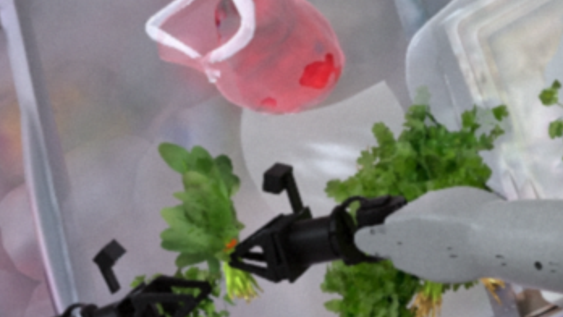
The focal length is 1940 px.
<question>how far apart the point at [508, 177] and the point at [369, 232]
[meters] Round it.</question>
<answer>About 0.3 m.</answer>
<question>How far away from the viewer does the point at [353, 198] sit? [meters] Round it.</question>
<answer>About 2.4 m.</answer>
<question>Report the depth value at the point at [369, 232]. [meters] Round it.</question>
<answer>About 2.3 m.</answer>
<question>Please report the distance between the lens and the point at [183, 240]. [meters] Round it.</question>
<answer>About 2.4 m.</answer>
